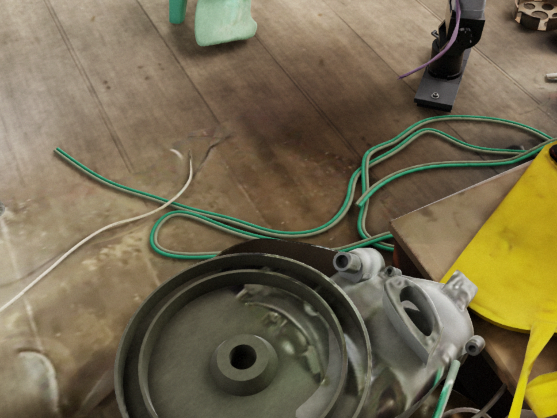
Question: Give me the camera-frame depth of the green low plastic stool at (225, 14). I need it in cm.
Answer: About 148.4 cm

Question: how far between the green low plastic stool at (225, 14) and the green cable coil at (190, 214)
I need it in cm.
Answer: About 51.3 cm

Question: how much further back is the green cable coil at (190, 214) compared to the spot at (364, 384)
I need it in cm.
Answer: About 42.7 cm

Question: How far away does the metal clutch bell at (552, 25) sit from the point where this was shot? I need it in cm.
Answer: About 148.2 cm

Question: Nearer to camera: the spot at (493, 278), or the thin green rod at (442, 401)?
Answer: The thin green rod at (442, 401)

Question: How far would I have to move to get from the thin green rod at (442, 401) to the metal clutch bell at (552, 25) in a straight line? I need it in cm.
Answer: About 102.7 cm

